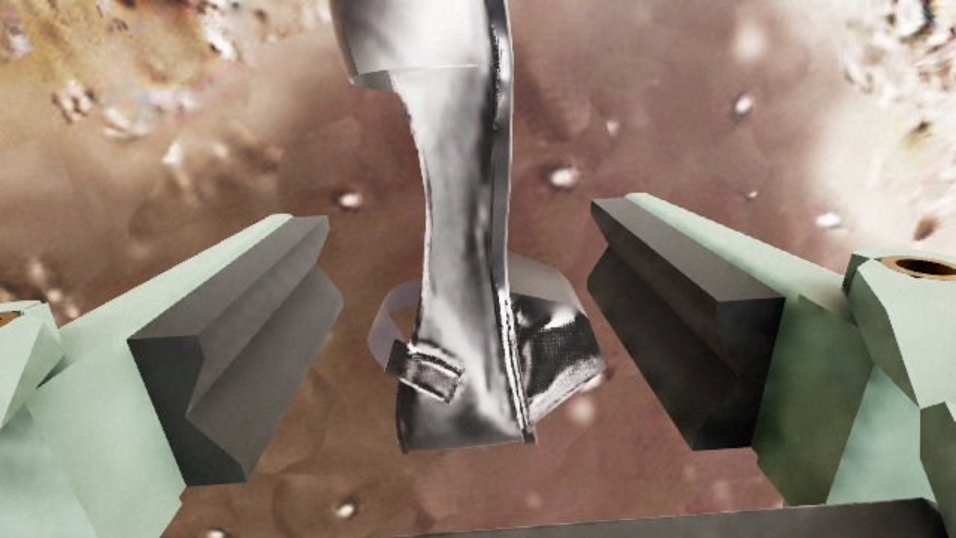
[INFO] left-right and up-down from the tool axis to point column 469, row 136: Right 0.2 cm, then up 2.2 cm.
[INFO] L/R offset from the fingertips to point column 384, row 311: Left 2.8 cm.
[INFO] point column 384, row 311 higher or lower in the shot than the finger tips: Lower.
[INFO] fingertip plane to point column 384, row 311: 4.5 cm.
